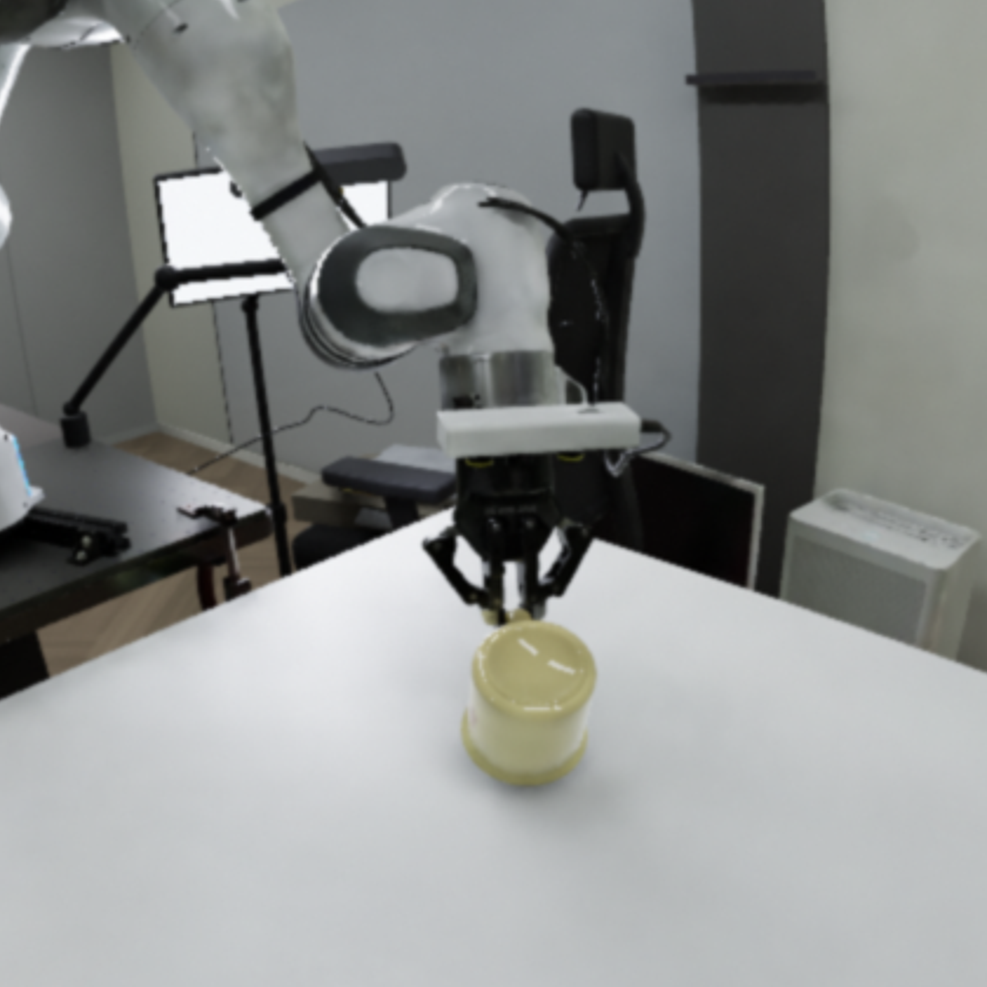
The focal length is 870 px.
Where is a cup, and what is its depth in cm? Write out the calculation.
Pixel: (541, 661)
Endpoints: (515, 784), (544, 620)
Size in pixels = sqrt((544 - 515)^2 + (784 - 620)^2) = 167 px
True size: about 12.2 cm
Distance from the camera = focal length * true size / size in pixels = 870 * 12.2 / 167 = 63.6 cm
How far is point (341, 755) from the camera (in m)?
0.671
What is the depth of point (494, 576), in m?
0.652
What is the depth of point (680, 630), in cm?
80.0
